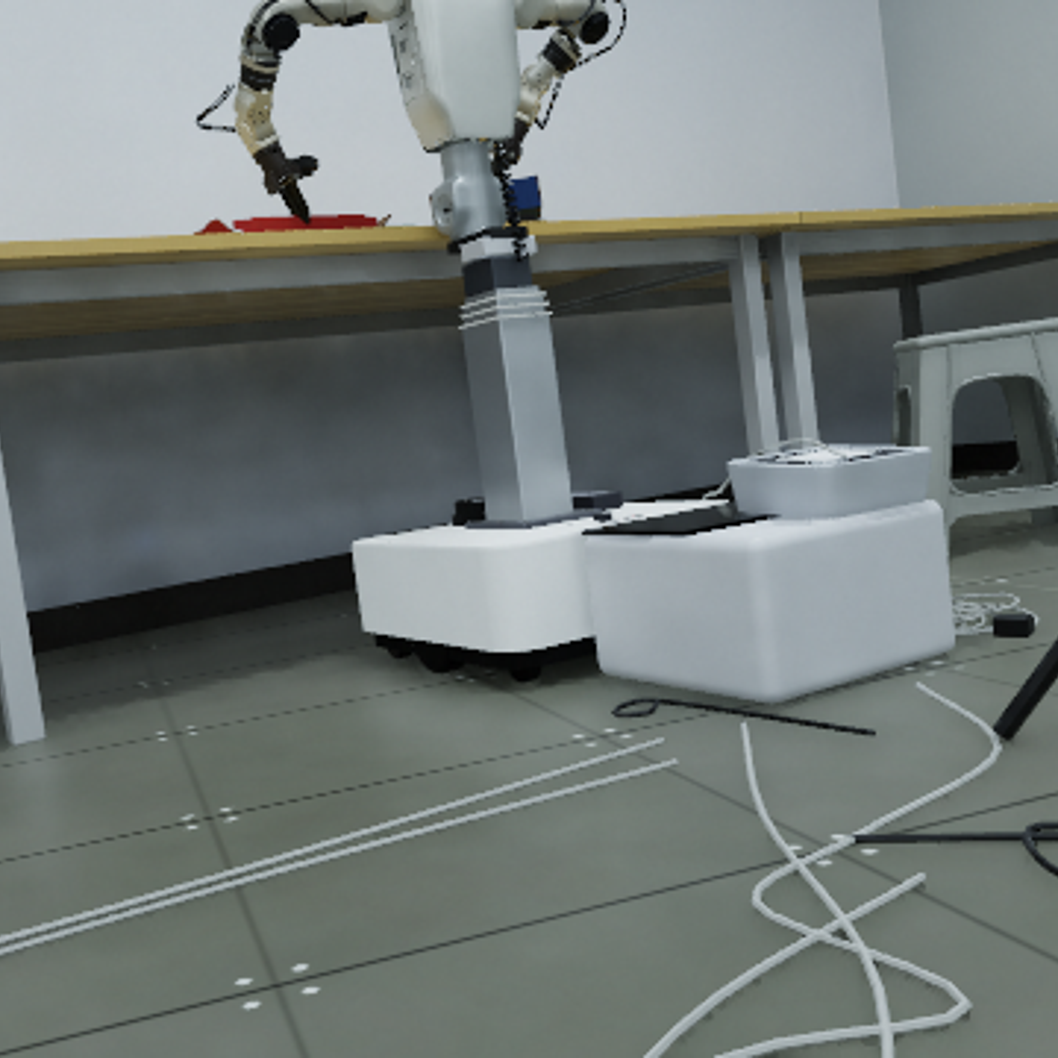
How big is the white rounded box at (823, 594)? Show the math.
True span ≈ 49.0 cm
Edges: (594, 618), (948, 582)
Span in pixels = √((948 - 594)² + (618 - 582)²) = 356 px
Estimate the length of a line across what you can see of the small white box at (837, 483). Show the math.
True span ≈ 26.1 cm
Edges: (731, 483), (928, 483)
Span in pixels = 928 - 731 = 197 px
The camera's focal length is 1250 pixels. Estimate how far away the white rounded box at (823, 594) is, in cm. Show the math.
Distance from the camera = focal length × true span / span in pixels = 1250 × 49.0 / 356 = 172.1 cm
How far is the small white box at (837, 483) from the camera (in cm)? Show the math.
Distance from the camera = focal length × true span / span in pixels = 1250 × 26.1 / 197 = 165.6 cm
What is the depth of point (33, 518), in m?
2.980
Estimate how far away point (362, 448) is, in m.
3.440
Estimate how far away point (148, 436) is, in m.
3.126
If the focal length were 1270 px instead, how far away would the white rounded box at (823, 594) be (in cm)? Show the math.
Distance from the camera = focal length × true span / span in pixels = 1270 × 49.0 / 356 = 174.8 cm
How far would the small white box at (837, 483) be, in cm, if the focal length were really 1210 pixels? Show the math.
Distance from the camera = focal length × true span / span in pixels = 1210 × 26.1 / 197 = 160.3 cm
